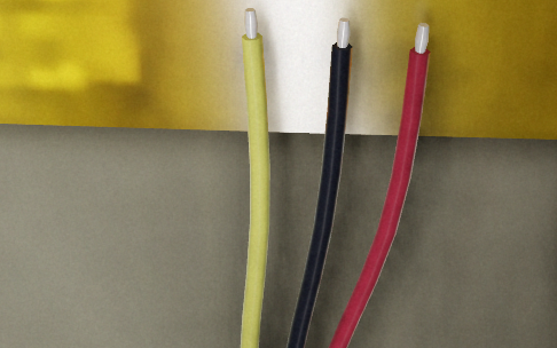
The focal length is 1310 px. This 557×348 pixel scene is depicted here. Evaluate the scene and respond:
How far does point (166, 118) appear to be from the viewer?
0.09 m

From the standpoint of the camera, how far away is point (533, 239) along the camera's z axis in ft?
0.33

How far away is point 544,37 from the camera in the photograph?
0.291 feet

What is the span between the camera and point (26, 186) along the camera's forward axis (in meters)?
0.10

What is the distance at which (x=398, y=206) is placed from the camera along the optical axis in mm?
91

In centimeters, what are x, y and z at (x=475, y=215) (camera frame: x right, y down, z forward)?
(1.5, 0.3, 9.9)

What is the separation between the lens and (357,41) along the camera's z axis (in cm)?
9.0

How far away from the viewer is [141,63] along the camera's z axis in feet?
0.30

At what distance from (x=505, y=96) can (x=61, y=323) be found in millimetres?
40

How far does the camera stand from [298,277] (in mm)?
102

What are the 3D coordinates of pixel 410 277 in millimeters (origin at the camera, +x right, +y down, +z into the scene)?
(10, 8, 102)

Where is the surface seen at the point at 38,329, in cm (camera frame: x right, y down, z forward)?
(-1.9, 1.2, 10.6)

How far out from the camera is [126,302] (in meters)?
0.10
